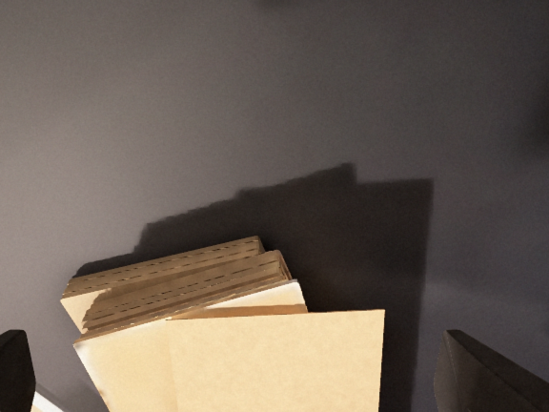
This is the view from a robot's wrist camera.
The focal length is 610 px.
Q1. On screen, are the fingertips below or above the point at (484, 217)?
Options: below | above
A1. below

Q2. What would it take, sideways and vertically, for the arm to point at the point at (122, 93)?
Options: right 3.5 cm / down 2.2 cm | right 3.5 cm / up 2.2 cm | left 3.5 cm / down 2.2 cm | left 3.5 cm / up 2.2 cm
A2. left 3.5 cm / up 2.2 cm

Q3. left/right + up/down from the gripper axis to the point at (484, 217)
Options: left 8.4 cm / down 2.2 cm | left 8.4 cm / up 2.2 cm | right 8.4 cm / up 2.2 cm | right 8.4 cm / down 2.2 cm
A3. right 8.4 cm / down 2.2 cm

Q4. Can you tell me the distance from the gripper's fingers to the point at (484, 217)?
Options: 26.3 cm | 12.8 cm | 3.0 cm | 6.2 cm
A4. 12.8 cm

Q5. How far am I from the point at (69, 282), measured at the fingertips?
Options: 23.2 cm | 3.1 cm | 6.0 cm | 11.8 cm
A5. 11.8 cm

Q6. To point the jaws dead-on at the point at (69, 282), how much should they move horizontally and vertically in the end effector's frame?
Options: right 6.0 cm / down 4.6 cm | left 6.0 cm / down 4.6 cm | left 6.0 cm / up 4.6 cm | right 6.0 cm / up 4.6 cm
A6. left 6.0 cm / down 4.6 cm

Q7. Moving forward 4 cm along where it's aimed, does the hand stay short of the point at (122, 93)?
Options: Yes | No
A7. Yes

